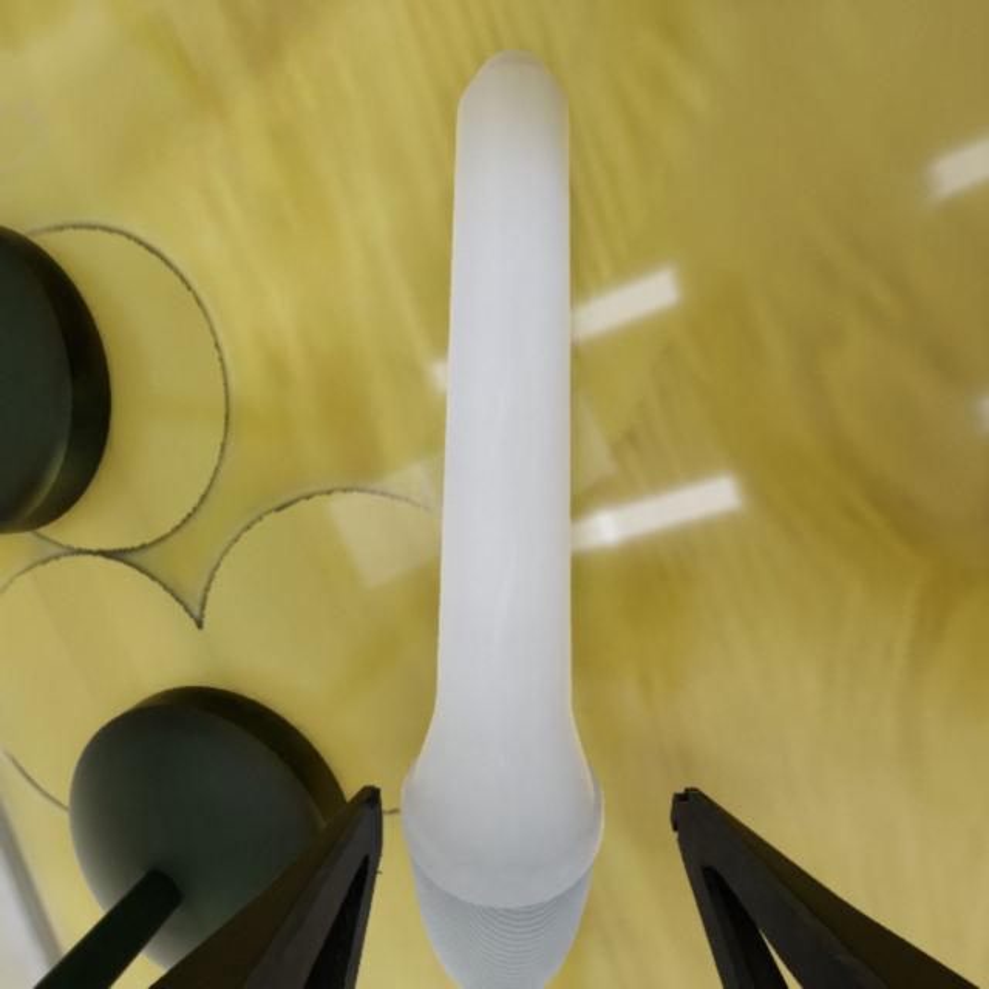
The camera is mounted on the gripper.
Which would be closer to the fingertips, the surface at x=95, y=872 or the surface at x=166, y=748?
=> surface at x=166, y=748
Looking at the image, how far left or right of the fingertips is the surface at x=513, y=251 (meters)?
=> left: 0.005
My hand camera: how far up or down to the surface at x=513, y=251 from my aim (meters)?
=> up: 0.130
What's the approach-axis offset to the surface at x=513, y=251 from the fingertips (meters)? Digits only.
=> 0.007
